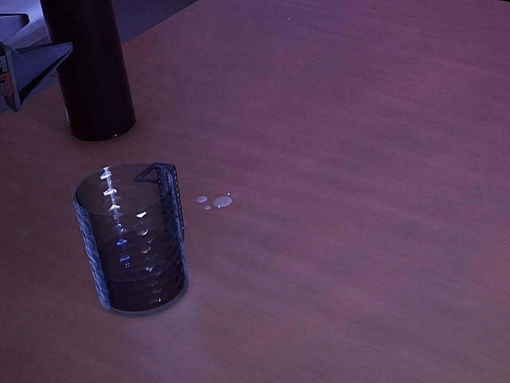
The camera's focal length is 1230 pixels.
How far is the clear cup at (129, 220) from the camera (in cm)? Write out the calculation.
True size ~ 12.1 cm
Edge pixels: (121, 162), (143, 316)
Apparent size = sqrt((143 - 121)**2 + (316 - 162)**2) = 156 px
Distance from the camera = focal length * true size / apparent size = 1230 * 12.1 / 156 = 95.4 cm
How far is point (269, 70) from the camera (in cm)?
128.5
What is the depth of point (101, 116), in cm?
118.5
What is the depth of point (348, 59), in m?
1.284
